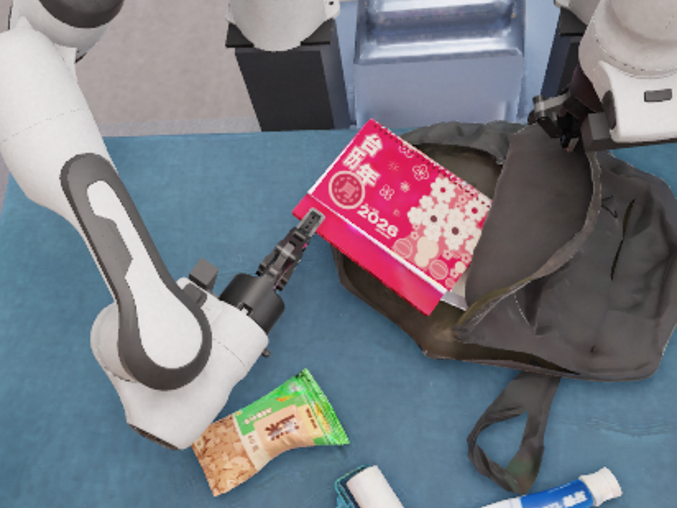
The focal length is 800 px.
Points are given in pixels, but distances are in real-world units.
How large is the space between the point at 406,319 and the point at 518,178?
0.246 m

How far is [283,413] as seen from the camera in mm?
1029

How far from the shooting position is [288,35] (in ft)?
4.215

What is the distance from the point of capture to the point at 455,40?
1332 millimetres

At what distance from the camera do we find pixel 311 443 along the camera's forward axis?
1.035 metres

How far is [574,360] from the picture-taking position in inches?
40.78

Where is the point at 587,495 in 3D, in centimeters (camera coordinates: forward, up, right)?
(98.9, -28.0, 27.6)

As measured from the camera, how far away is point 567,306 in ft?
3.418

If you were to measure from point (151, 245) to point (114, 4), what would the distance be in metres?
0.256

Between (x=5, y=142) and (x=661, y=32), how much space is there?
23.92 inches

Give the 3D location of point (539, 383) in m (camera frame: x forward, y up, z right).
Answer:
(1.061, -0.163, 0.240)

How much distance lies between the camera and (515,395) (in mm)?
1062

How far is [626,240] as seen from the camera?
1.114 meters

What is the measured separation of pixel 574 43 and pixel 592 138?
557 millimetres
